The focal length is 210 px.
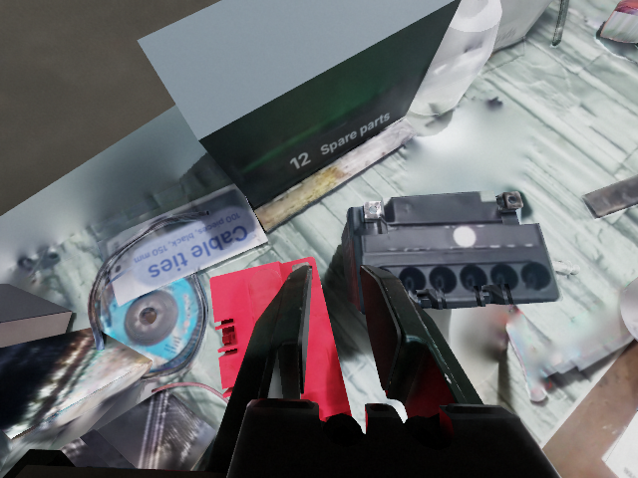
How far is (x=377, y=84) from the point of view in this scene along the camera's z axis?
0.180 metres

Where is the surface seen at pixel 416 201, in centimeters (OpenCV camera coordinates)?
(6.1, -2.3, 13.1)

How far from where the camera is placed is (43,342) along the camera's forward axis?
165 millimetres

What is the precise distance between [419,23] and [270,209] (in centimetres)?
19.3

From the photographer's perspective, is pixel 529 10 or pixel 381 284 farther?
pixel 529 10

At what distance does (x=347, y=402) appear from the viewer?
0.385ft

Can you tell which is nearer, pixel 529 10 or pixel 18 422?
pixel 18 422

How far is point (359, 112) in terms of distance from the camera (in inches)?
7.83

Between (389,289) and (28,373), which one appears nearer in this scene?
(389,289)

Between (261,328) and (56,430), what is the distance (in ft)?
0.609

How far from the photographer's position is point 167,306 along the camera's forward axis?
206 mm

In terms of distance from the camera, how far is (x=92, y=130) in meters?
0.756

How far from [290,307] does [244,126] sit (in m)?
0.129

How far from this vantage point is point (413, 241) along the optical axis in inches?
4.94

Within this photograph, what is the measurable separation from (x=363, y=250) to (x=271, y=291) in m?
0.062

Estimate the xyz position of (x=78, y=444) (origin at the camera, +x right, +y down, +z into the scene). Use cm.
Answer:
(-14.4, 12.3, 12.5)

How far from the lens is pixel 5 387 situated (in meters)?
0.129
